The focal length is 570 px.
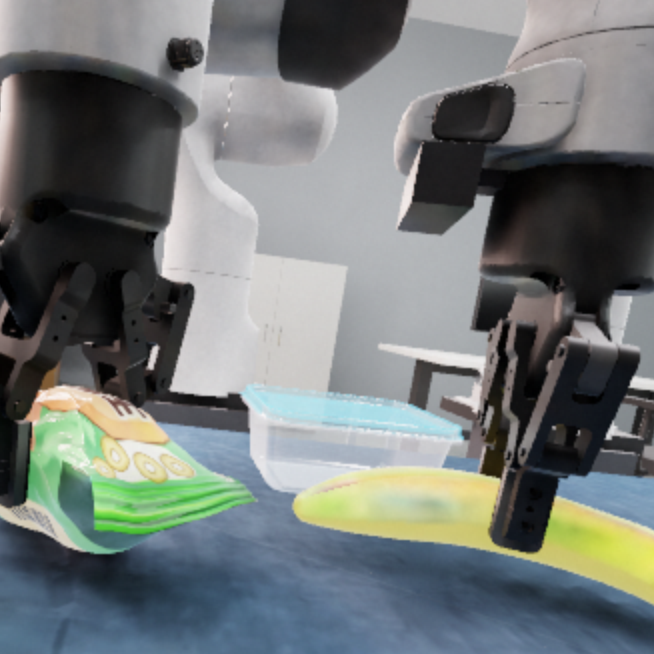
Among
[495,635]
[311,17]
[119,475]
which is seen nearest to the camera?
[119,475]

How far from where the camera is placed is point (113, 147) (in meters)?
0.206

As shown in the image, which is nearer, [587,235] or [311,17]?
[587,235]

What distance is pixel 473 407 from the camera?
88.4 cm

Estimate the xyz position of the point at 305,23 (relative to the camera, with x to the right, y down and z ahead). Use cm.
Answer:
(-1.6, -14.3, 29.3)

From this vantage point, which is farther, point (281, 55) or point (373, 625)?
point (281, 55)

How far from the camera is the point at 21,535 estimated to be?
0.772 feet

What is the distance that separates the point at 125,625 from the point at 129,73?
0.658ft

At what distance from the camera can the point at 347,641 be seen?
0.698ft

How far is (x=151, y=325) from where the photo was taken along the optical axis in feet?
0.931

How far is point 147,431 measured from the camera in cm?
22.1

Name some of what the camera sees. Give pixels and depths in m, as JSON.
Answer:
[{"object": "yellow banana", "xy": [439, 515], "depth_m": 0.284}]

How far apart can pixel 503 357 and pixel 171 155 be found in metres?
0.194

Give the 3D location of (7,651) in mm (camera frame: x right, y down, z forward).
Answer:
(-103, 105, 157)

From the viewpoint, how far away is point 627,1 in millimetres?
265

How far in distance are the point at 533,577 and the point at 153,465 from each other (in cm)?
22.2

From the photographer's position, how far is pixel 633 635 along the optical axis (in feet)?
0.900

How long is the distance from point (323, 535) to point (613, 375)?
0.162 meters
